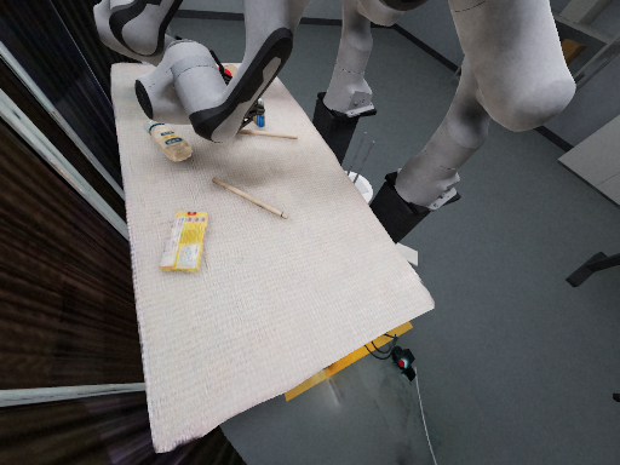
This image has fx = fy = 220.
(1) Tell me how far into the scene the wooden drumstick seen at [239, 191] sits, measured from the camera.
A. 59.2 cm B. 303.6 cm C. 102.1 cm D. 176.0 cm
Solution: A.
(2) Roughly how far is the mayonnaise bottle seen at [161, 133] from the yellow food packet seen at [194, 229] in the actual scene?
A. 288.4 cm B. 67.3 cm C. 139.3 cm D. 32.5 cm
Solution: D.
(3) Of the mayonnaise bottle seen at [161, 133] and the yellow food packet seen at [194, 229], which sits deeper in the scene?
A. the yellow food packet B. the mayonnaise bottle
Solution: B.
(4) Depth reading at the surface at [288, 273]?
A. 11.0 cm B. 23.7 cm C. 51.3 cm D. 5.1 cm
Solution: C.
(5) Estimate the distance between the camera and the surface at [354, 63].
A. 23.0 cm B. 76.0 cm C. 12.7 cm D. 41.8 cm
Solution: B.
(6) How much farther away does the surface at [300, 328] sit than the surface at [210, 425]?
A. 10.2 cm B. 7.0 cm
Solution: A.
